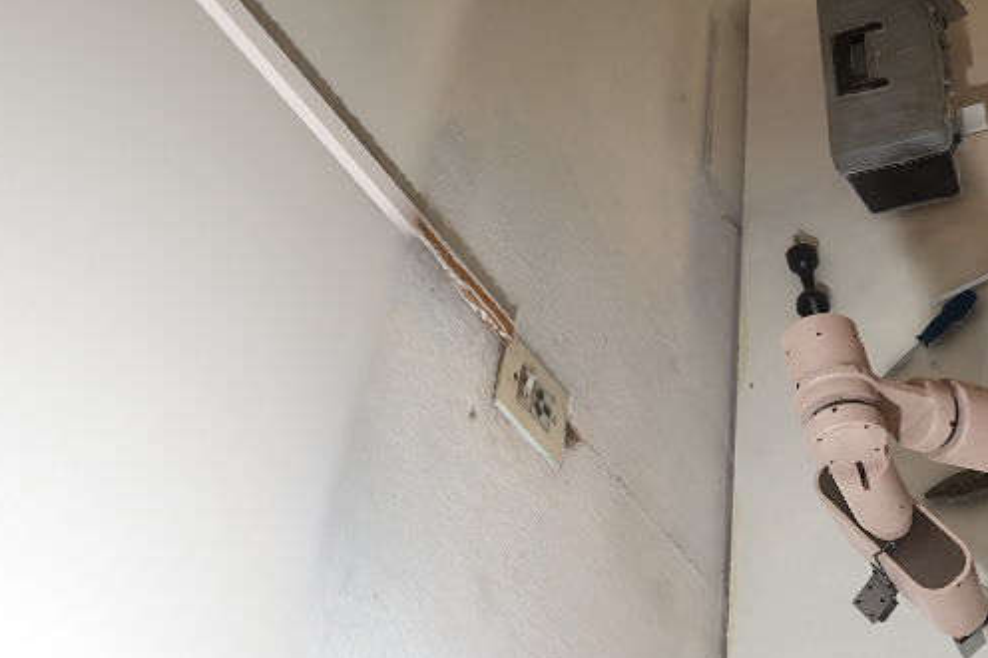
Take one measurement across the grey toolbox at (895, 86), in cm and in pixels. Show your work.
Physical size ~ 15.0 cm
Edges: (824, 101), (951, 75)
Size in the image = sqrt((951 - 824)**2 + (101 - 75)**2) = 130 px
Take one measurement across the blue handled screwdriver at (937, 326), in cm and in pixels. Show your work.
Physical size ~ 13.1 cm
Edges: (890, 374), (973, 291)
Size in the image = sqrt((973 - 890)**2 + (374 - 291)**2) = 117 px
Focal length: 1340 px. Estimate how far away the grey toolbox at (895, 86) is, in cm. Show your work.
Distance = focal length * physical size / size in the image = 1340 * 15.0 / 130 = 154.6 cm
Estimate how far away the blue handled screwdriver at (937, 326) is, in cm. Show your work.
Distance = focal length * physical size / size in the image = 1340 * 13.1 / 117 = 150.0 cm
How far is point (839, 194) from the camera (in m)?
1.713
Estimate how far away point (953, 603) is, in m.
1.055
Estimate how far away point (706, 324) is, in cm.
157.6
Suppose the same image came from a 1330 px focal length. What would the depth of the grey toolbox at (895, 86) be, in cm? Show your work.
Distance = focal length * physical size / size in the image = 1330 * 15.0 / 130 = 153.5 cm
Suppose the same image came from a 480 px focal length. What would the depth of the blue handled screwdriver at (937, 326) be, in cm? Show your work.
Distance = focal length * physical size / size in the image = 480 * 13.1 / 117 = 53.7 cm
